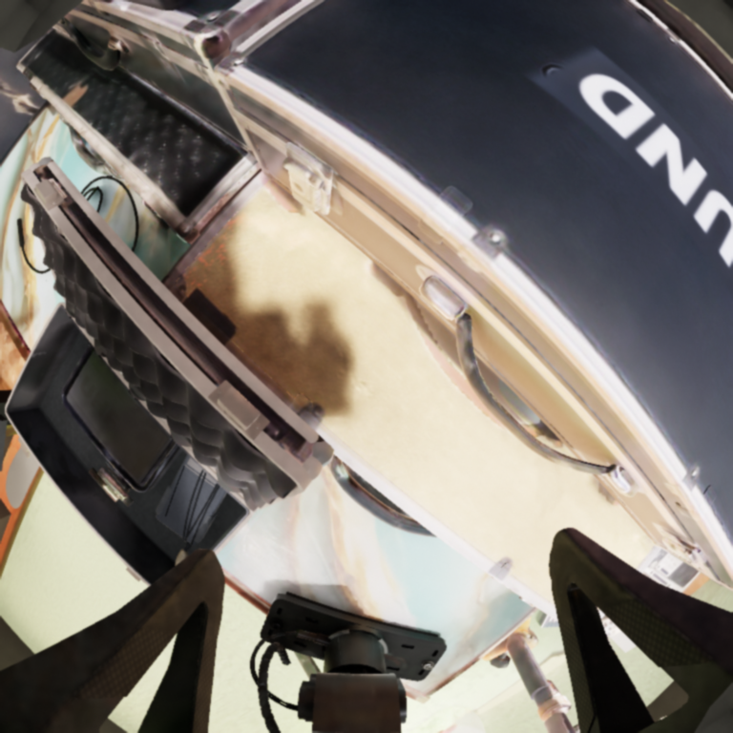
[request] Work out which of the surface at (x=470, y=492) and the silver framed black case seen at (x=108, y=274) is closer to the camera.
[reply] The silver framed black case seen at (x=108, y=274) is closer to the camera.
[request] Camera distance of the surface at (x=558, y=468), in meters?
[reply] Roughly 0.256 meters.
[request] What's the depth of the surface at (x=512, y=638) in this frame, in meters?
[reply] It's 0.531 meters away.
[request] Would the surface at (x=704, y=486) be farther from the viewpoint than the surface at (x=417, y=362)?
[reply] no
[request] Is the surface at (x=168, y=132) farther from the camera than the surface at (x=704, y=459), or is it the other way around?
[reply] It would be the surface at (x=168, y=132).
[request] How long would a straight line from the silver framed black case seen at (x=108, y=274) to the surface at (x=168, y=132) be, in meters?
[reply] I'd say 0.190 meters.
